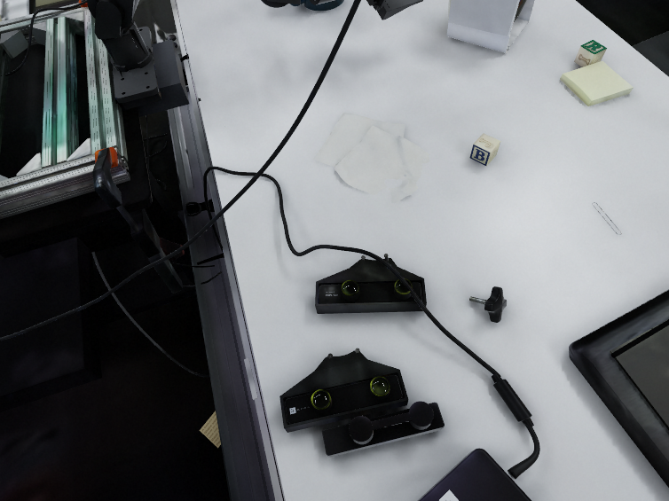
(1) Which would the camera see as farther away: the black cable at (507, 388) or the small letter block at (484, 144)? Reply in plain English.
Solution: The small letter block is more distant.
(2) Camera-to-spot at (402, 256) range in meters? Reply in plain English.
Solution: Approximately 0.58 m.
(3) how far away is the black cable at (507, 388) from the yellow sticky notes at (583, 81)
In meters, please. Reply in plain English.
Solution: About 0.54 m apart.
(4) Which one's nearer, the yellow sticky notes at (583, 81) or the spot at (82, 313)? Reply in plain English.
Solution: It's the yellow sticky notes at (583, 81).
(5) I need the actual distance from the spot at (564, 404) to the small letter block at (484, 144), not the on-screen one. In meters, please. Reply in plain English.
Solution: That's roughly 0.36 m.
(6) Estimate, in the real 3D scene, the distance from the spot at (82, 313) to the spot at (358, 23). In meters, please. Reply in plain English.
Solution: It comes to 1.03 m.
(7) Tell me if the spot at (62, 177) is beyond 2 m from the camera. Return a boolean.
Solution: False
